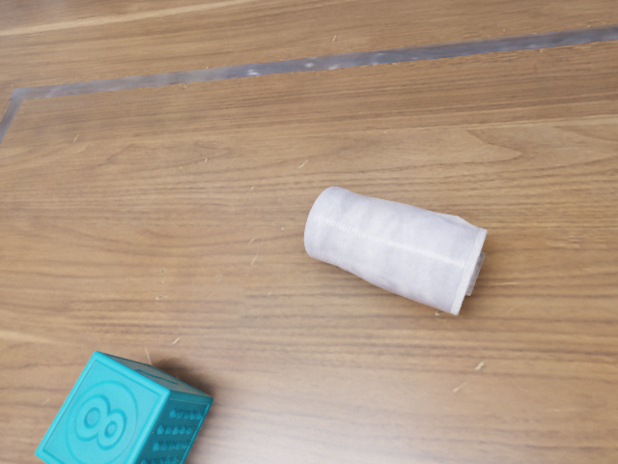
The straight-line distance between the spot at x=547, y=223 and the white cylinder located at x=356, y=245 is 125 mm.
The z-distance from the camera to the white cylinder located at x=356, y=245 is 229 mm.
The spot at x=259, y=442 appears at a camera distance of 239 mm.
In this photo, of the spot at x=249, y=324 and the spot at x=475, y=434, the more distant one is the spot at x=249, y=324.
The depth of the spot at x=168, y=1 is 448 mm.
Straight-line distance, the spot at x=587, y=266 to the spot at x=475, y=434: 117 mm.
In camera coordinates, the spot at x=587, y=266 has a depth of 242 mm.
